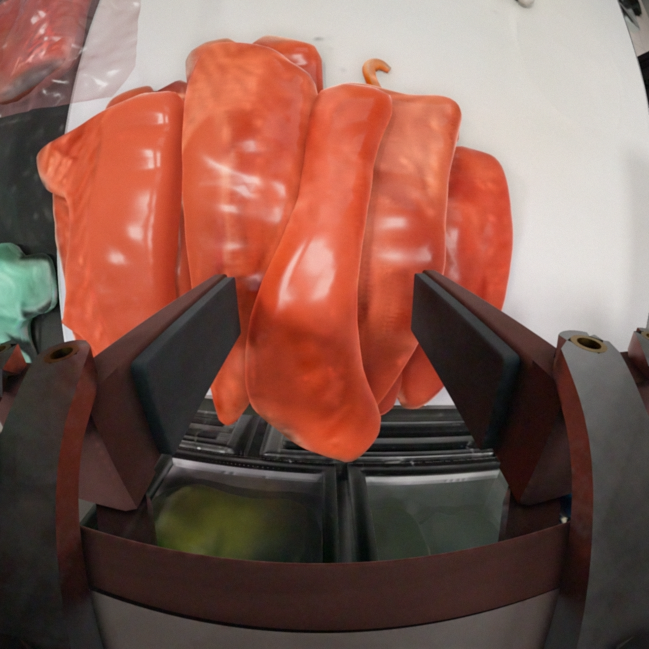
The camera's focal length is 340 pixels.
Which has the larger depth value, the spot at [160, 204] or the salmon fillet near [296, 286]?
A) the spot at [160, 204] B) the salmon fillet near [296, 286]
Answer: A) the spot at [160, 204]
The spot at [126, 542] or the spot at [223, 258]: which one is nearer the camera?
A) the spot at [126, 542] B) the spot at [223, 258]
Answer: A) the spot at [126, 542]
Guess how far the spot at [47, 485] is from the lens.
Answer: 1.7 centimeters.
